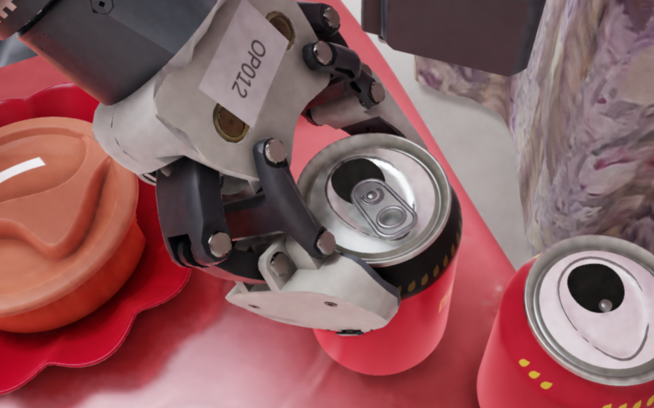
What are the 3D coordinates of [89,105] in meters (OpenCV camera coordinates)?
(-0.151, -0.063, 0.423)

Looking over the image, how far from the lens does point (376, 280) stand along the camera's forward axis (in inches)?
8.35

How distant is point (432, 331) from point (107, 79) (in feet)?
0.570

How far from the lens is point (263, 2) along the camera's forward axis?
0.688ft

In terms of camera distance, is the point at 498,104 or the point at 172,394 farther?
the point at 498,104

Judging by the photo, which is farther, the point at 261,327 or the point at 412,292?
the point at 261,327

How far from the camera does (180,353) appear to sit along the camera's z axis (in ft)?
1.162

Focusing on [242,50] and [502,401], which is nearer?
[242,50]

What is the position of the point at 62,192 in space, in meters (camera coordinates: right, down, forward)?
(-0.143, -0.006, 0.361)

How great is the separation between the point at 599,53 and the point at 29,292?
0.471 m

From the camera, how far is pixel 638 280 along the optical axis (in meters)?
0.235

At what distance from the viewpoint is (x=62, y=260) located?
1.144 feet

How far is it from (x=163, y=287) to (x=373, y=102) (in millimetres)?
171

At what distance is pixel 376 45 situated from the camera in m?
1.126

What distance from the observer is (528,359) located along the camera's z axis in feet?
0.765

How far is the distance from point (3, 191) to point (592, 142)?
0.513 metres

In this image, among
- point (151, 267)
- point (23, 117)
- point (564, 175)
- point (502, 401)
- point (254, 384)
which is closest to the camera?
point (502, 401)

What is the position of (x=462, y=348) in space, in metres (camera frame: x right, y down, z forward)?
(0.070, 0.075, 0.342)

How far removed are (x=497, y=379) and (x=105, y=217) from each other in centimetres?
21.9

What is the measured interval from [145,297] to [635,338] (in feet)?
0.786

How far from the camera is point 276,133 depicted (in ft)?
0.678

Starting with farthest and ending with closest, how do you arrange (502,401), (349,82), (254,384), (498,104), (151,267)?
1. (498,104)
2. (151,267)
3. (254,384)
4. (502,401)
5. (349,82)

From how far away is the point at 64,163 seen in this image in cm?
38.6
